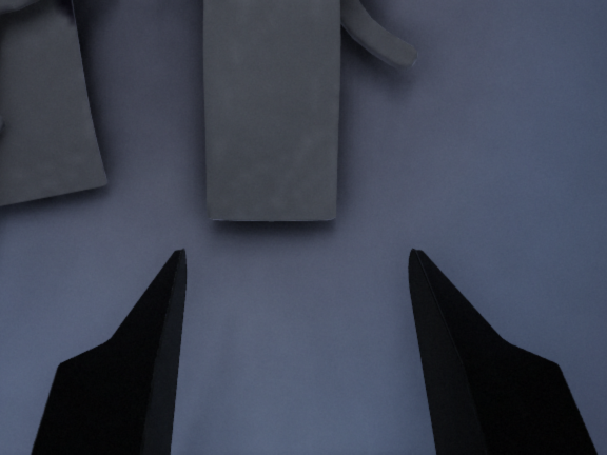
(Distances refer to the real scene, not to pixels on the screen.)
How far do you reckon the point at 530,291 is from the point at 513,389? Answer: Best guess: 8.4 cm.
What's the camera's distance to the point at 151,379? Answer: Roughly 9.1 cm from the viewpoint.
How far apart, point to point, are the point at 96,24 and the point at 202,90? Answer: I'd say 3.2 cm.
Given the point at 513,389 and the point at 96,24, return the one farther from the camera. Answer: The point at 96,24 is the more distant one.
